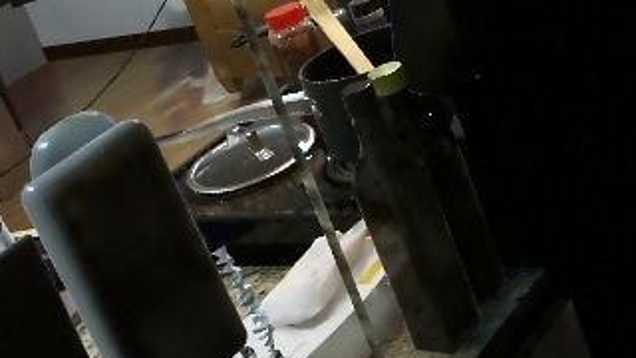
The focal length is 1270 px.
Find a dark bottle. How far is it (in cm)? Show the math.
Pixel: (386, 201)
Edges: (367, 117), (453, 353)
Size in the image = √((453 - 367)² + (353 - 117)²) = 251 px
Actual size ≈ 24.2 cm
Depth = focal length × actual size / size in the image = 1270 × 24.2 / 251 = 122.4 cm
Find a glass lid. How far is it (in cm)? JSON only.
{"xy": [253, 148], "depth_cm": 164.3}
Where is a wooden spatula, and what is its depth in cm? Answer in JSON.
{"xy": [354, 52], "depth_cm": 162.5}
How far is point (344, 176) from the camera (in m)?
1.526
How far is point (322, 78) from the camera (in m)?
1.628
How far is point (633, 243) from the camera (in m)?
1.510
